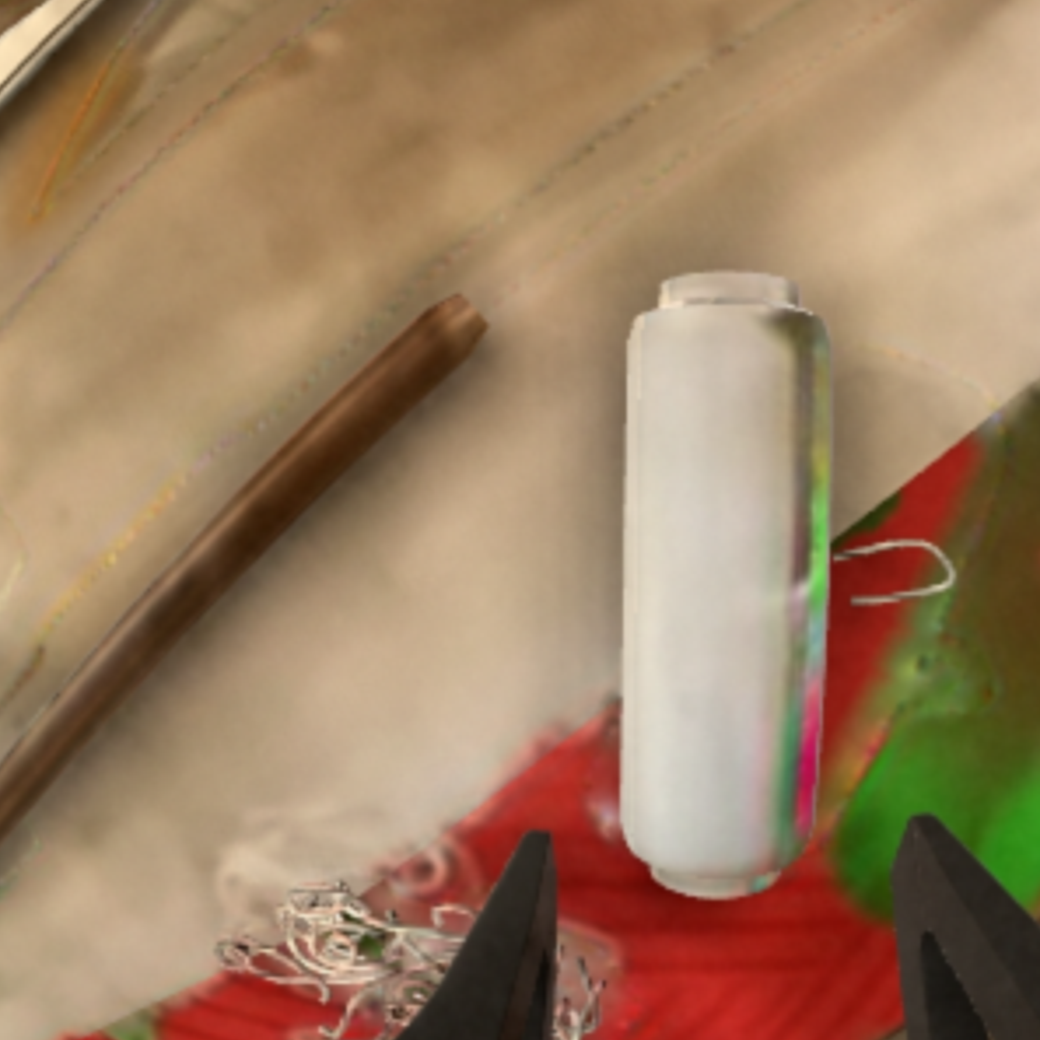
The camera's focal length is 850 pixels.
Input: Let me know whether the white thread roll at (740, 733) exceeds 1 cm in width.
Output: Yes.
